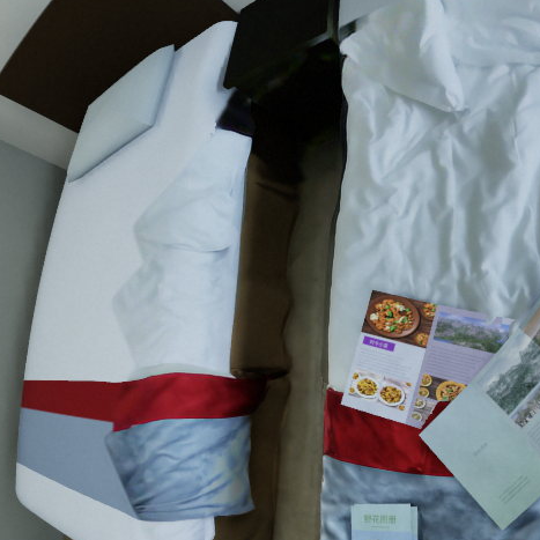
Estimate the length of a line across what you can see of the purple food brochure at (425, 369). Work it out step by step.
True size ~ 21.9 cm
Endpoints: (410, 425), (443, 306)
Size in pixels = sqrt((443 - 410)**2 + (425 - 306)**2) = 123 px
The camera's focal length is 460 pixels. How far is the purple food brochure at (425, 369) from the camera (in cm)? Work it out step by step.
Distance from the camera = focal length * true size / size in pixels = 460 * 21.9 / 123 = 81.9 cm
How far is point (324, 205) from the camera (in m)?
1.759
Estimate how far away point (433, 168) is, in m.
0.896
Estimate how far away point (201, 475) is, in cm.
121.9
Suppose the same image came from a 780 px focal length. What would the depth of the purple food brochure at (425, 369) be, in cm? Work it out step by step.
Distance from the camera = focal length * true size / size in pixels = 780 * 21.9 / 123 = 138.9 cm
